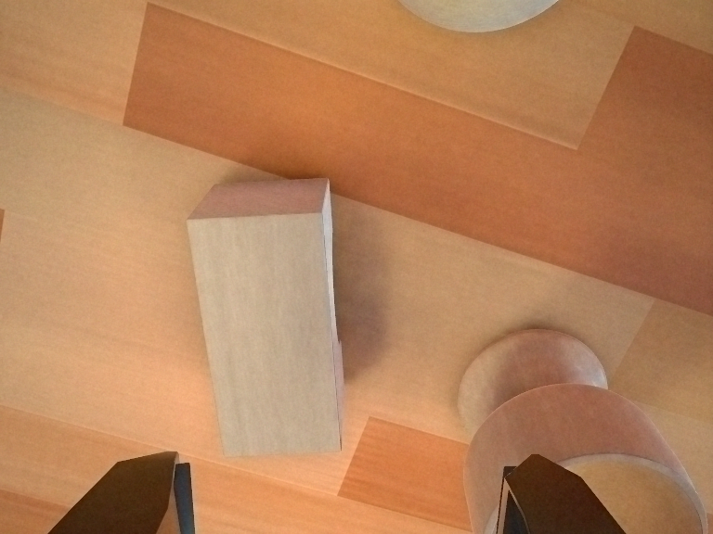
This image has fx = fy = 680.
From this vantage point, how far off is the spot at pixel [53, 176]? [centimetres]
approx. 16.9 cm
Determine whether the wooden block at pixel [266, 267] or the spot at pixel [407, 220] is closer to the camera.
the wooden block at pixel [266, 267]
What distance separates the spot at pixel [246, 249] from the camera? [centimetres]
approx. 14.4 cm
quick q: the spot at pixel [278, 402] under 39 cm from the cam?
yes
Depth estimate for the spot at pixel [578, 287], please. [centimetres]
approx. 18.0 cm
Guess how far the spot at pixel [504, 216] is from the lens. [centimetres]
approx. 17.2 cm
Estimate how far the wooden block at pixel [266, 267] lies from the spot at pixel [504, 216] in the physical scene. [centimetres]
approx. 6.4 cm
